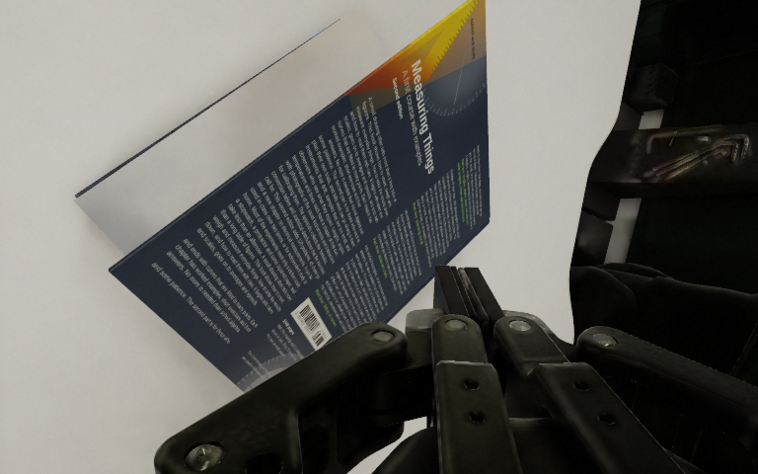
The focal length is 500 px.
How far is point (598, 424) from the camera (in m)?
0.083
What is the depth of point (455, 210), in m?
0.377
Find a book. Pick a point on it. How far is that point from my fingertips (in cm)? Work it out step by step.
Where the fingertips would meet: at (454, 294), depth ≈ 16.8 cm
Book: at (388, 194), depth ≈ 30.5 cm
Ahead = object depth - fingertip depth = 30.5 - 16.8 = 13.7 cm
Right of the fingertips ≈ -2.0 cm
Down from the fingertips ≈ -4.5 cm
Distance = sqrt(ahead^2 + right^2 + down^2) = sqrt(13.7^2 + (-2.0)^2 + (-4.5)^2) = 14.6 cm
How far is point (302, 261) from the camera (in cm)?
28.0
